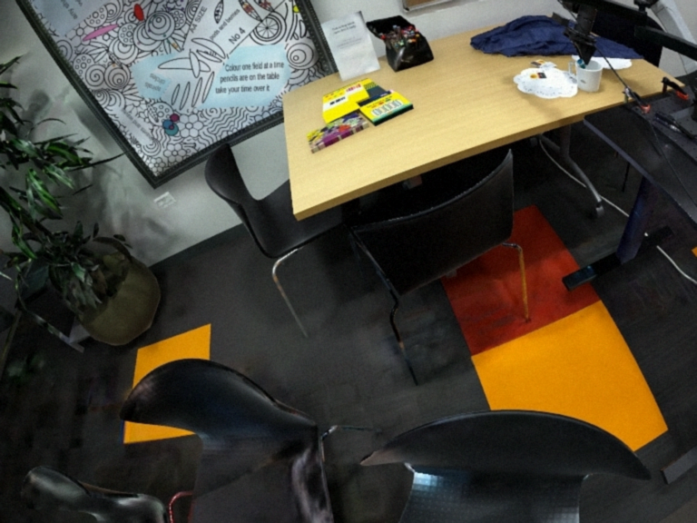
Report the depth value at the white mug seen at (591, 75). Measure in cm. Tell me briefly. 85.4 centimetres from the camera.
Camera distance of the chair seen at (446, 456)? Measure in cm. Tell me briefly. Roughly 58.8 centimetres from the viewpoint.
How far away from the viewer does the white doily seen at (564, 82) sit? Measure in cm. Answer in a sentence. It's roughly 98.0 centimetres from the lens.
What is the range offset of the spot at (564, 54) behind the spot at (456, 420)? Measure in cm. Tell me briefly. About 60.3 centimetres.
